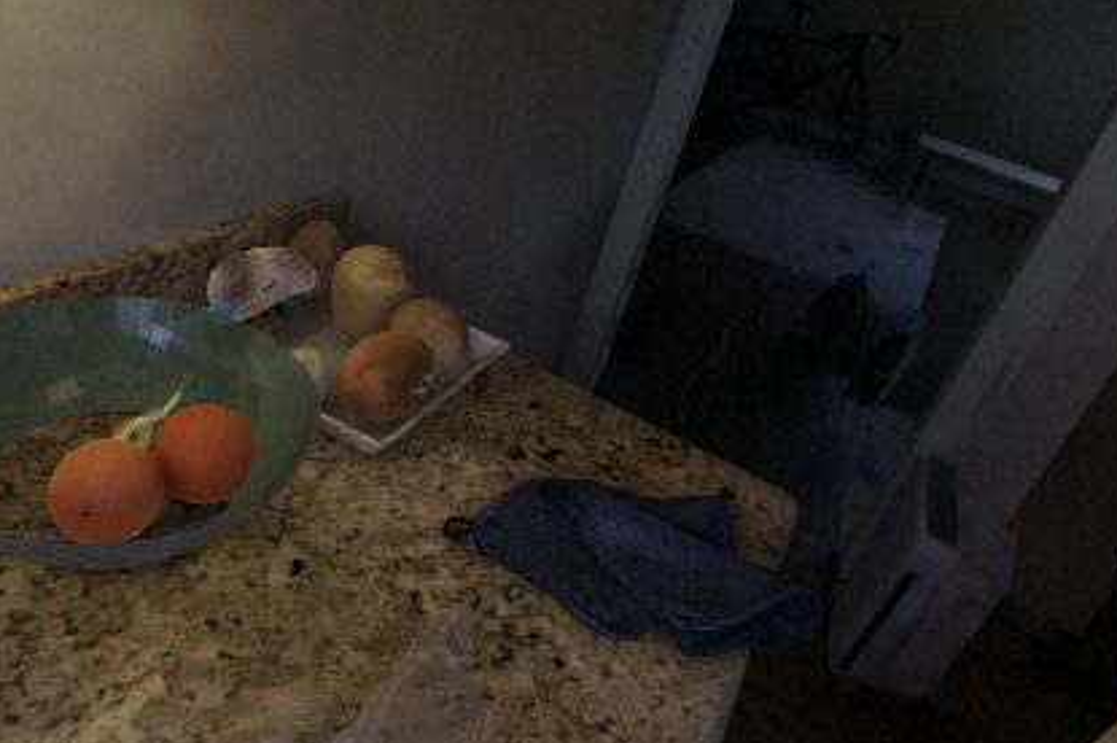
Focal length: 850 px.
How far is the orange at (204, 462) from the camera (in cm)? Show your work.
True size ≈ 7.3 cm
Opposite edges: (204, 404), (204, 502)
Size in the image = 502 - 404 = 98 px
Distance = focal length × true size / size in the image = 850 × 7.3 / 98 = 63.3 cm
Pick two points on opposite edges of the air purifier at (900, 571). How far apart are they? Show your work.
True size ≈ 54.0 cm
Opposite edges: (839, 675), (958, 474)
Size in the image = √((958 - 839)² + (675 - 474)²) = 234 px
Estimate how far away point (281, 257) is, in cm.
87.2
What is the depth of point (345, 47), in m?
0.969
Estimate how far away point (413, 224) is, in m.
1.298
